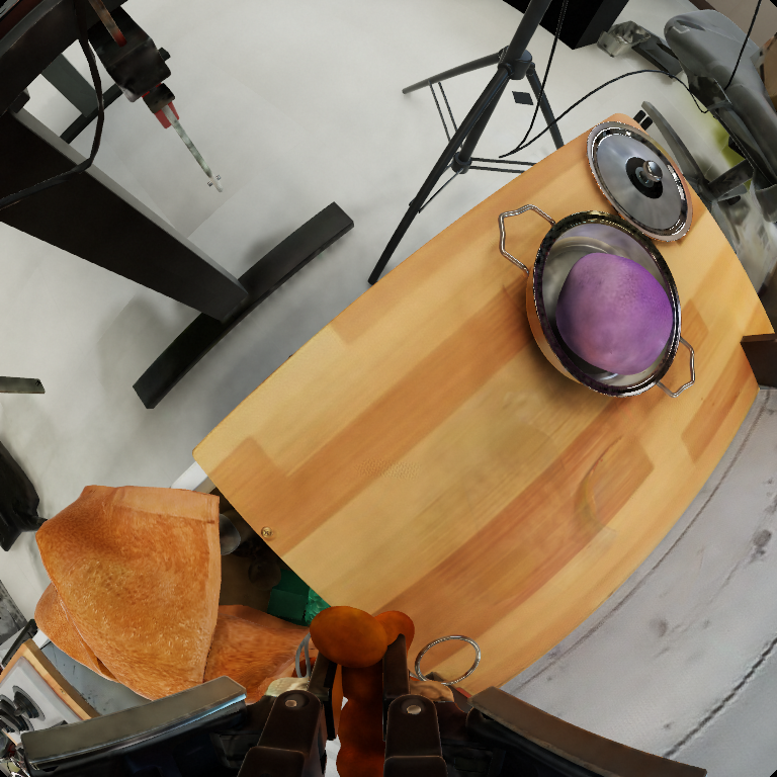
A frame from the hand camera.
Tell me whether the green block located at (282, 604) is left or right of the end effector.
Left.
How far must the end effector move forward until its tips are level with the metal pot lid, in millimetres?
~58 mm.
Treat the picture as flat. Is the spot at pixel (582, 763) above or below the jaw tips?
Below.
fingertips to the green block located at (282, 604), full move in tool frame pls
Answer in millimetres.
76 mm to the left, 64 mm down, 151 mm forward.
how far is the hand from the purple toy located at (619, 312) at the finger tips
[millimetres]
~168 mm.
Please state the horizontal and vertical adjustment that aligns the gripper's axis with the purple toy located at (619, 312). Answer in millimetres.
107 mm to the right, 128 mm up.
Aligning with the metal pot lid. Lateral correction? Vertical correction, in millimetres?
169 mm to the right, 256 mm up.
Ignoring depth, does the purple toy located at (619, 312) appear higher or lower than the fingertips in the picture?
Higher.
